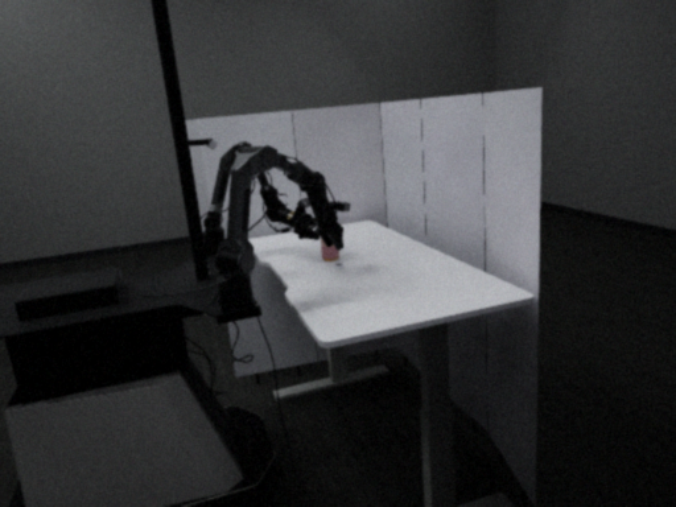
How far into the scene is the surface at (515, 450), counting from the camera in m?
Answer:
around 1.69m
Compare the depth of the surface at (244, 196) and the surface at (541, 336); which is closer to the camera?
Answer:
the surface at (244, 196)
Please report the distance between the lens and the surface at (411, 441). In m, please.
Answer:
around 2.04m
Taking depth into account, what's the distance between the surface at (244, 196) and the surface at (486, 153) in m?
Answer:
around 0.78m
